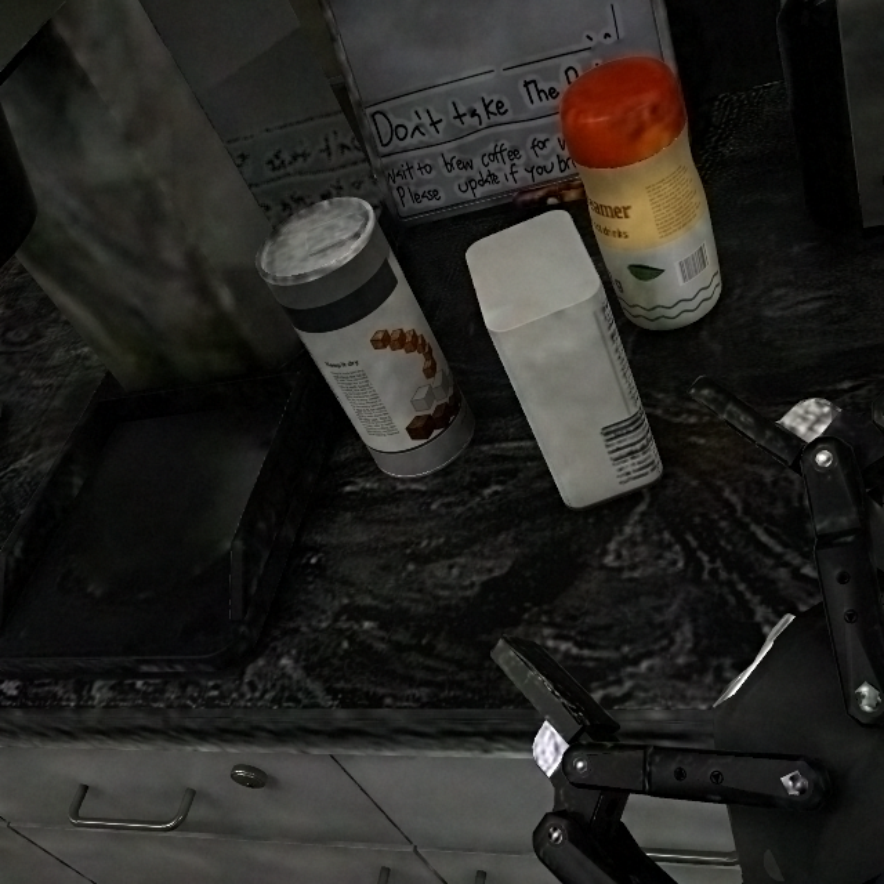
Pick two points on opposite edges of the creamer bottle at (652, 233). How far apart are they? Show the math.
True span ≈ 7.3 cm
Opposite edges: (599, 249), (709, 217)
Apparent span = √((709 − 599)² + (249 − 217)²) = 115 px
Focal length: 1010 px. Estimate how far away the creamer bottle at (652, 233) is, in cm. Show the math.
Distance from the camera = focal length × true span / apparent span = 1010 × 7.3 / 115 = 64.1 cm
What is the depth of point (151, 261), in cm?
70.9
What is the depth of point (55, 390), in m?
0.96
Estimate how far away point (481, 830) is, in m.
0.69
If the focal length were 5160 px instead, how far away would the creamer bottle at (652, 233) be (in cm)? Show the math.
Distance from the camera = focal length × true span / apparent span = 5160 × 7.3 / 115 = 327.5 cm
